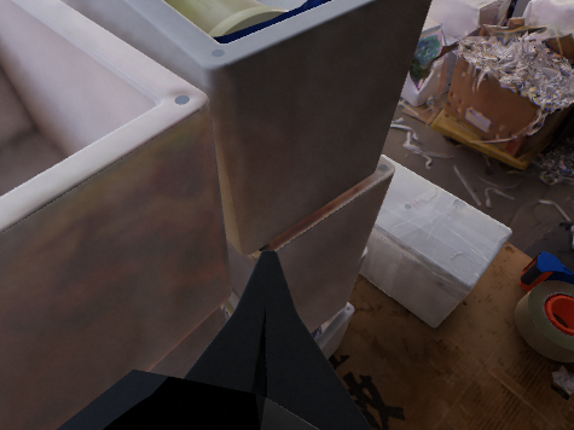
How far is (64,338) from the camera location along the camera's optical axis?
159 mm

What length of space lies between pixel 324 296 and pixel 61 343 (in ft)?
1.153

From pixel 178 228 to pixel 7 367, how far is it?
78 millimetres

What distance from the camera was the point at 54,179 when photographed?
0.123 m

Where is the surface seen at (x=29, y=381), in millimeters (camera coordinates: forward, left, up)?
(158, 100, -65)

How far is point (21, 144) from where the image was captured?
0.336 meters

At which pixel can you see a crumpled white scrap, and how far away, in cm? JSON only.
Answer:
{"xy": [566, 383], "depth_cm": 68.0}

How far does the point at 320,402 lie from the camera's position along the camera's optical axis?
75 mm

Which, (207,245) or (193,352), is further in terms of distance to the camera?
(193,352)

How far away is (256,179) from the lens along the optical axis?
0.227 metres

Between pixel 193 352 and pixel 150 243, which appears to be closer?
pixel 150 243

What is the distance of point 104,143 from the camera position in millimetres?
133

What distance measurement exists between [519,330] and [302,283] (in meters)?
0.546

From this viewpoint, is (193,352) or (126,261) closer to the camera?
(126,261)

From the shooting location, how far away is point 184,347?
1.205 ft

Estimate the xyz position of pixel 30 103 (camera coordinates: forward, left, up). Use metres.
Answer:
(0.307, 0.194, 0.085)

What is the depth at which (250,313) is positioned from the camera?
0.100m

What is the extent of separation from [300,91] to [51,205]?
125 millimetres
